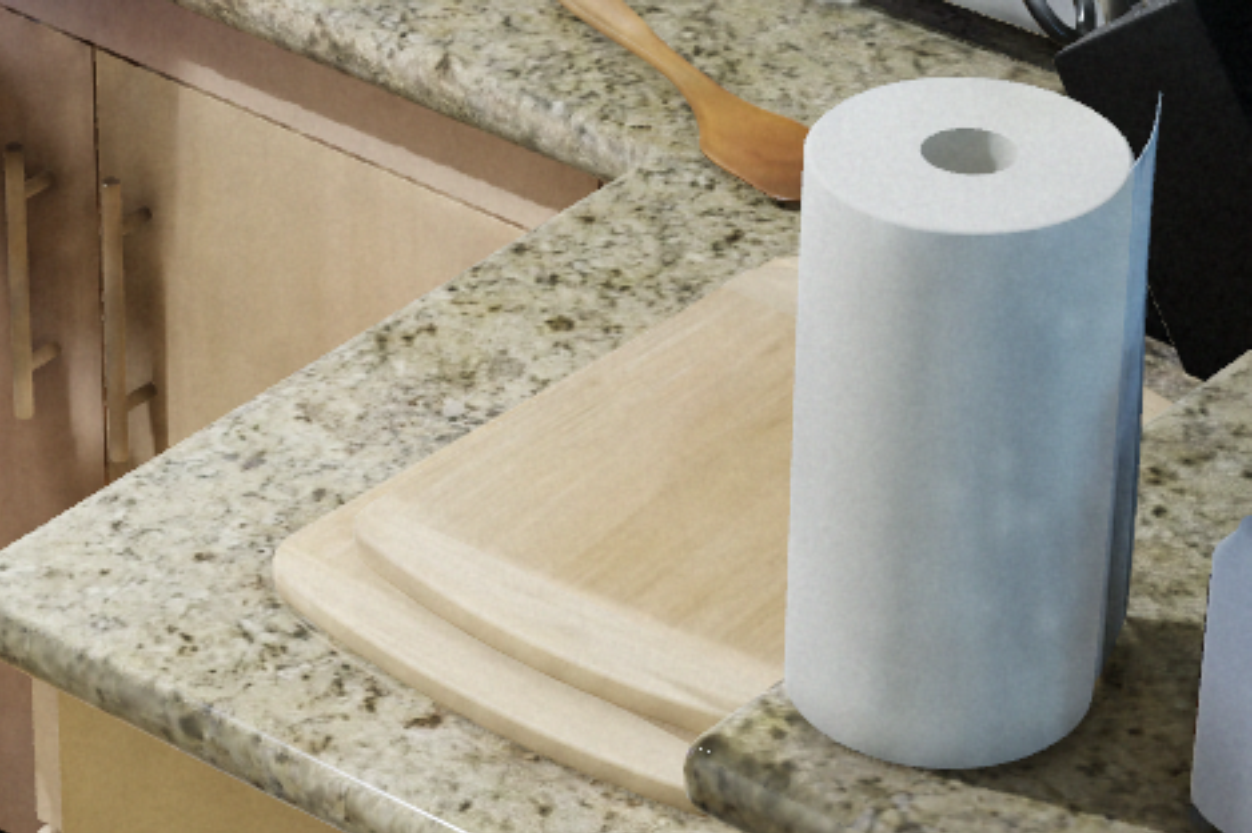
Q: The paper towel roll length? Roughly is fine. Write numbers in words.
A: one foot
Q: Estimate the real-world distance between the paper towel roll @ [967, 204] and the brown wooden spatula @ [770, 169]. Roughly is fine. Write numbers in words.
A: three feet
